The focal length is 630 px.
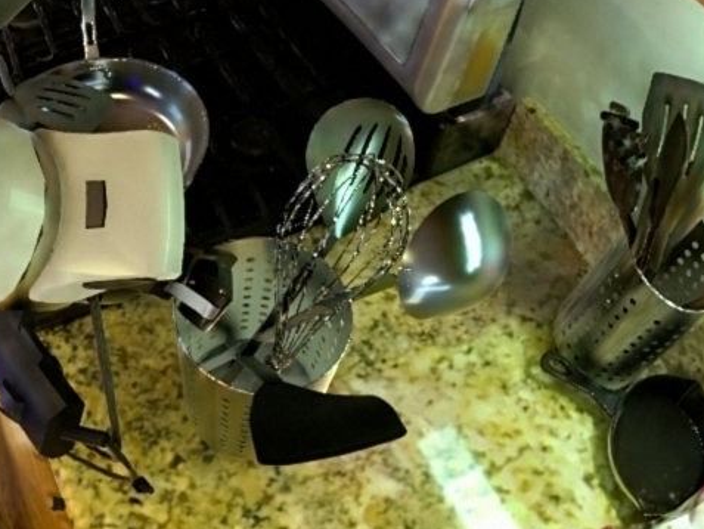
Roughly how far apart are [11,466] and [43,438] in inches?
50.93

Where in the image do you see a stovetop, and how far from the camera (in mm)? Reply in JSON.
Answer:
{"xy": [267, 62], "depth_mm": 811}

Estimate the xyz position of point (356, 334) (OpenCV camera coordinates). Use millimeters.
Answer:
(5, 72, 648)

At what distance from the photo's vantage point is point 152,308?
0.629 m

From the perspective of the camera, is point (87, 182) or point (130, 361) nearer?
point (87, 182)

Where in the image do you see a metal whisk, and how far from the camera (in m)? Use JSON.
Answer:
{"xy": [272, 362], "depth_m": 0.475}

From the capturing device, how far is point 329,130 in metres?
0.441

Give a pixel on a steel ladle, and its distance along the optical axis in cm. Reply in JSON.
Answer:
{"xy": [444, 272], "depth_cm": 40.4}

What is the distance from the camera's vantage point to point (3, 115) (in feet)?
2.127

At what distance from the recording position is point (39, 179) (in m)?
0.232

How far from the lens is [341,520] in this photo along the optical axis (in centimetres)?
54.8

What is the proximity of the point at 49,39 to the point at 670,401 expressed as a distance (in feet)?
3.091

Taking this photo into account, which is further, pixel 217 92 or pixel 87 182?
pixel 217 92

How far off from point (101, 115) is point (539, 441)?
607 millimetres

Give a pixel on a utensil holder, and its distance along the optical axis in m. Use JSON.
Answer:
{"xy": [567, 336], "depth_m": 0.639}

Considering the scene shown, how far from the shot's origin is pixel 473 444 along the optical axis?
60.4cm

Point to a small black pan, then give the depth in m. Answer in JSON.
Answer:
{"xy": [644, 448], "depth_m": 0.617}

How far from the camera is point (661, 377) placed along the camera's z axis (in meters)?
0.632

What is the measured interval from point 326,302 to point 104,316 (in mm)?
295

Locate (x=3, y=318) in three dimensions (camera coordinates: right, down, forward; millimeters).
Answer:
(-182, 32, 295)

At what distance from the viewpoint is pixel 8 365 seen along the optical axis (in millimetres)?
288
